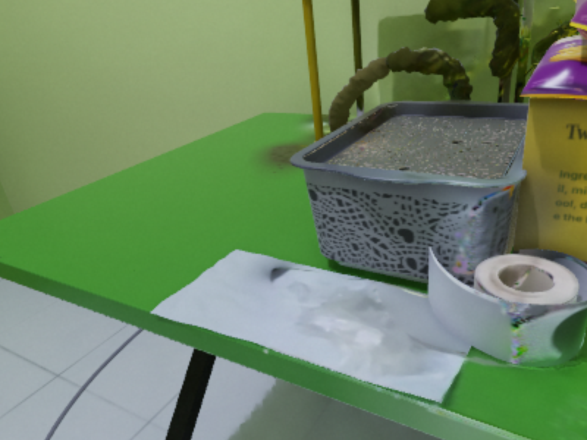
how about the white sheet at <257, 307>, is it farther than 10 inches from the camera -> yes
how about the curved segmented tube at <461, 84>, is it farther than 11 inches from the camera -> yes
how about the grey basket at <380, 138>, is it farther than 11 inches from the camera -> yes
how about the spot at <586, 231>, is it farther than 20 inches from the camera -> no
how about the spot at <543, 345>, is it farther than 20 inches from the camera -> no
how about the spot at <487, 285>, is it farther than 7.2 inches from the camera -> yes
